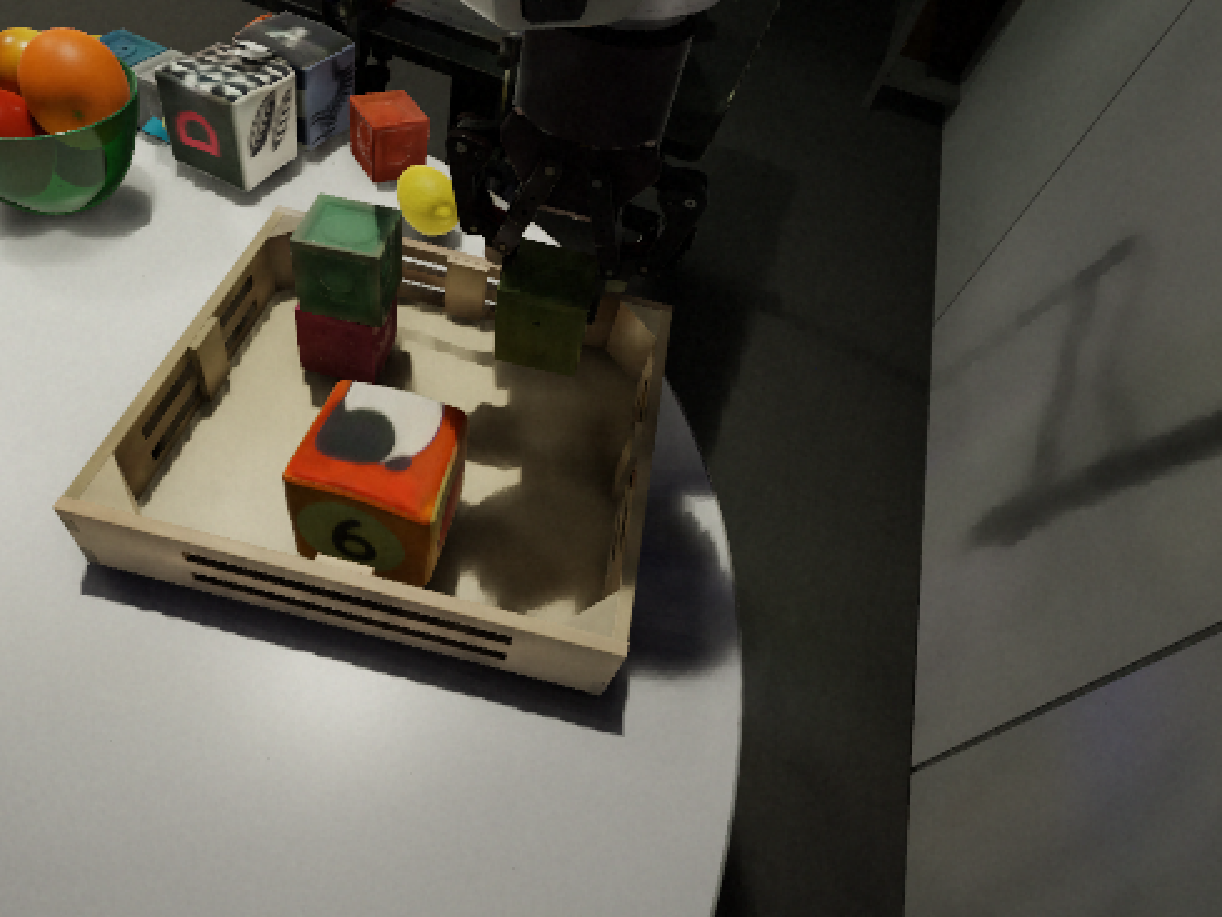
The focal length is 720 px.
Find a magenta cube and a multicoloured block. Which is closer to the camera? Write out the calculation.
Magenta cube: pixel (353, 343), depth ~ 47.8 cm
Multicoloured block: pixel (338, 480), depth ~ 35.5 cm
Comparison: 35.5 < 47.8
Closer to the camera: multicoloured block
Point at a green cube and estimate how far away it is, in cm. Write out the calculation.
Pixel: (538, 326)
Edges: (529, 367), (556, 245)
Size in the image = sqrt((556 - 529)**2 + (367 - 245)**2) = 125 px
Actual size ~ 7.6 cm
Distance from the camera = focal length * actual size / size in the image = 720 * 7.6 / 125 = 43.8 cm
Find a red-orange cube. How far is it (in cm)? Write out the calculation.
Pixel: (381, 123)
Edges: (389, 93), (389, 182)
Size in the image = 182 - 93 = 89 px
Actual size ~ 7.7 cm
Distance from the camera = focal length * actual size / size in the image = 720 * 7.7 / 89 = 62.3 cm
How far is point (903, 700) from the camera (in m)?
1.24
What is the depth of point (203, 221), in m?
0.59
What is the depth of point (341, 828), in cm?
34.4
